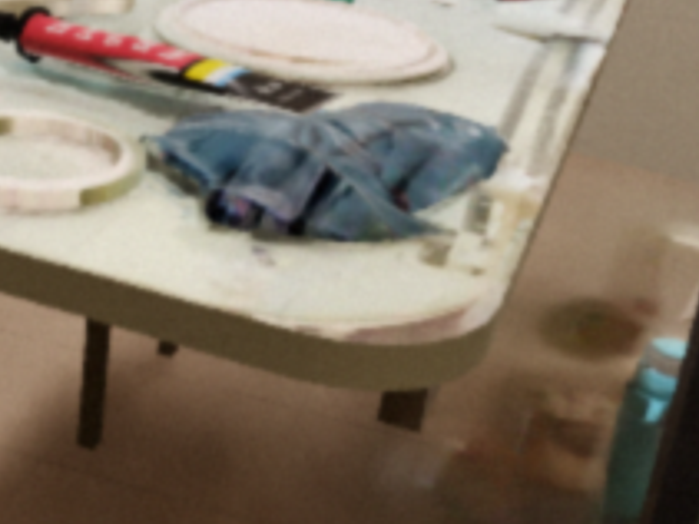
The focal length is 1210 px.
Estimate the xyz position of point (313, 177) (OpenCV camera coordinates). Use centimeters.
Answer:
(-1.5, -3.4, 48.9)

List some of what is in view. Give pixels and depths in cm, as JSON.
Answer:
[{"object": "blue rag", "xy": [352, 180], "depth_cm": 50.6}, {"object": "large pinkish-white disc", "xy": [329, 24], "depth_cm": 76.6}]

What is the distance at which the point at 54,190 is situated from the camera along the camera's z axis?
46.2cm

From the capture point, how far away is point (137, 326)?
1.395ft

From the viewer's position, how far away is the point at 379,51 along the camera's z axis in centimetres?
72.3

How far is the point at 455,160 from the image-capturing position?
21.99 inches

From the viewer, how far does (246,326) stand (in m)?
0.412

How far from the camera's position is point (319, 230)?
0.475 meters

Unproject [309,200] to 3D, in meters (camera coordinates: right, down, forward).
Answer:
(-0.016, -0.025, 0.482)

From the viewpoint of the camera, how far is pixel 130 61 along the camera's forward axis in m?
0.595

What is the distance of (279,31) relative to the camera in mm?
733
